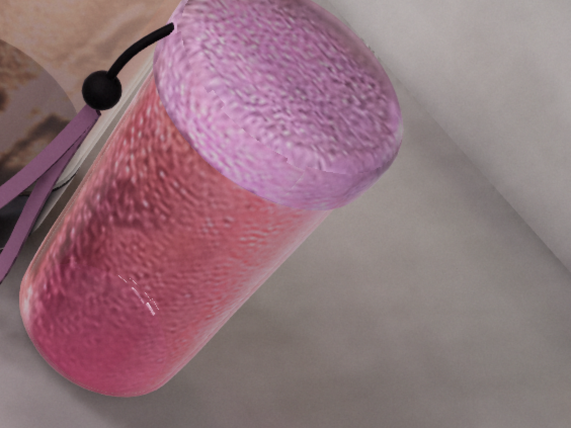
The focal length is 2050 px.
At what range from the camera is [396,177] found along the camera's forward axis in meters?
0.824

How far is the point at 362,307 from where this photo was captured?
29.96 inches

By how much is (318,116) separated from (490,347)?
225 mm

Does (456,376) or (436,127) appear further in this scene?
(436,127)

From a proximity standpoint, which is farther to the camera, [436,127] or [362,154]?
[436,127]

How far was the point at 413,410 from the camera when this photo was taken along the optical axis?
73.9 centimetres

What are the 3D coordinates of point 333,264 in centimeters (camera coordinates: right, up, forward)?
(1.8, -1.9, 76.8)

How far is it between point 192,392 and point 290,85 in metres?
0.140

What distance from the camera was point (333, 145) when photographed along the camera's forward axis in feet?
1.908

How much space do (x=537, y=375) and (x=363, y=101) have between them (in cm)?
22.2

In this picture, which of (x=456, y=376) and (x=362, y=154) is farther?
(x=456, y=376)

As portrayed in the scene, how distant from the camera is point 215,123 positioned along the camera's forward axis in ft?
1.872

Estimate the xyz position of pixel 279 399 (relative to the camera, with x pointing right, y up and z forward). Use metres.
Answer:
(-0.002, -0.064, 0.705)

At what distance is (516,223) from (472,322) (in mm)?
73

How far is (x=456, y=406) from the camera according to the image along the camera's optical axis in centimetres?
75.3

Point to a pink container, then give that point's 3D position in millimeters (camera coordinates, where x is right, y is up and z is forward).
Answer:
(130, 254), at (-46, -12, 612)

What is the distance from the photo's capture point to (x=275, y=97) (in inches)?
22.90

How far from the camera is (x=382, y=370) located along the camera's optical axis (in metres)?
0.744
